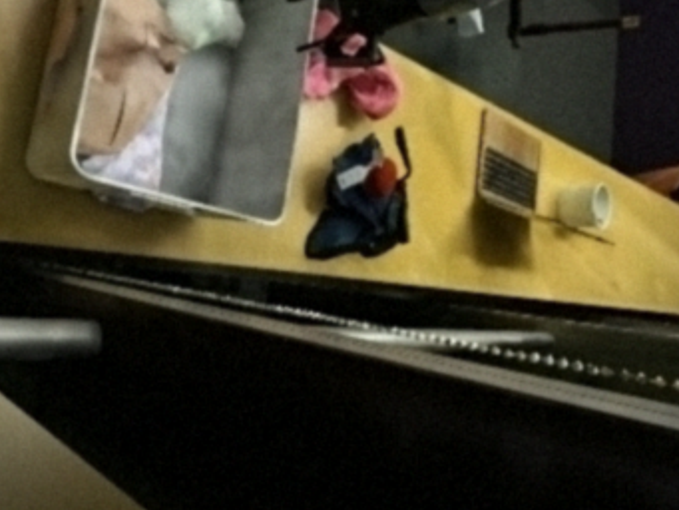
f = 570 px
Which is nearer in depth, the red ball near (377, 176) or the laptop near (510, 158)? The red ball.
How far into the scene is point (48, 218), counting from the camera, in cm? Roughly 64.4 cm.
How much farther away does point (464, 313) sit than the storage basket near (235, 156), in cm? 62.5 cm more distance.
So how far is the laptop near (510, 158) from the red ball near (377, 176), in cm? Somewhere around 63.1 cm.
